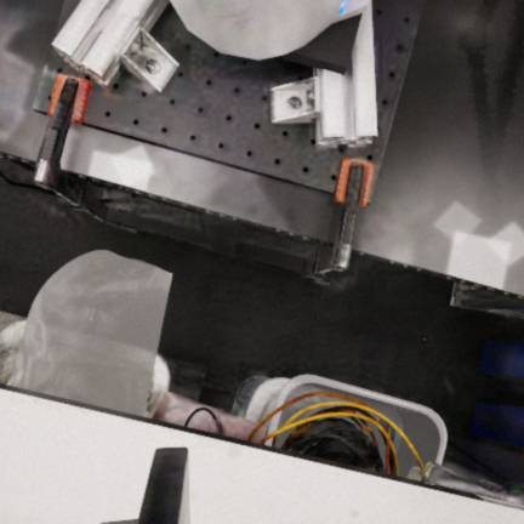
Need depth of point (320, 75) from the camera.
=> 56.0 centimetres
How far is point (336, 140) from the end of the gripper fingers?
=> 42.8 centimetres
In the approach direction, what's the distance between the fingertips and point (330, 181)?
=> 43.9 centimetres
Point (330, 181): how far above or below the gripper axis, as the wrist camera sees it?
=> 5.0 centimetres up
